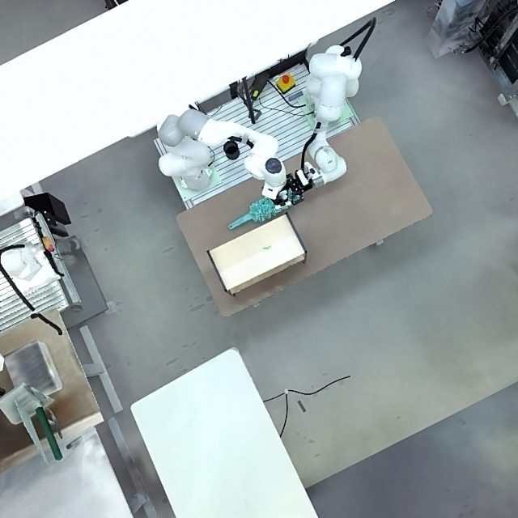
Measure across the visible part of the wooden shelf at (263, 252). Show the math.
Physical size ≈ 40.9 cm
Edges: (217, 275), (299, 236)
Size in the image = √((299 − 217)² + (275 − 236)²) = 91 px
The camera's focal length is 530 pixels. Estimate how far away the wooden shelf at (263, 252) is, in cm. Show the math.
Depth = focal length × physical size ÷ size in the image = 530 × 40.9 ÷ 91 = 238.2 cm
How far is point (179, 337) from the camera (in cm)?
358.6
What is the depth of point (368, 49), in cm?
377.8
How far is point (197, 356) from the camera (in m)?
3.559
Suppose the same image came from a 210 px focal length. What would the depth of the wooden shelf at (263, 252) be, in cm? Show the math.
Depth = focal length × physical size ÷ size in the image = 210 × 40.9 ÷ 91 = 94.4 cm
